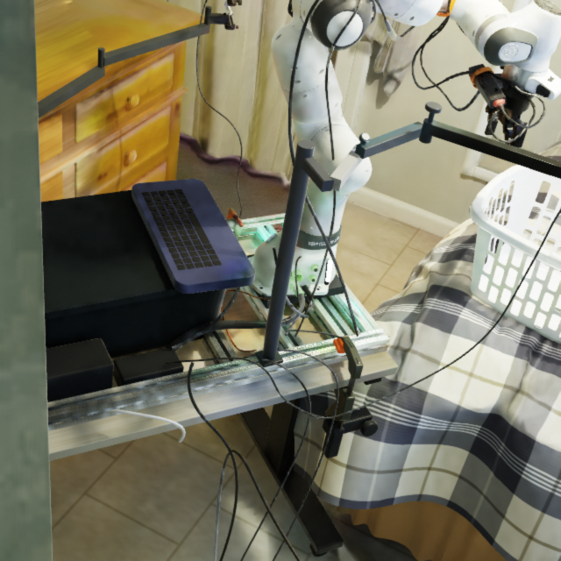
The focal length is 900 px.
Prompt: Between the white laundry basket at <495, 286> and pixel <154, 182>, what's the distance? Round it. Spell it out.
Response: Three feet.

Prompt: Could you figure out which of the white laundry basket at <495, 286> and the wooden furniture at <96, 117> is farther away?
Response: The wooden furniture.

Prompt: Is the keyboard at <191, 260> in front of pixel <478, 252>, as seen from the camera?
Response: Yes.

Prompt: What's the z-distance of pixel <199, 425> from the camera? Round it. Spell it out.
Response: Nine feet.

Prompt: Along the viewing direction, how far away is pixel <154, 182>? Round it. Spell it out.
Response: Seven feet.

Prompt: Pixel <80, 460>: more than 3 feet from the lens or not?
Response: Yes.

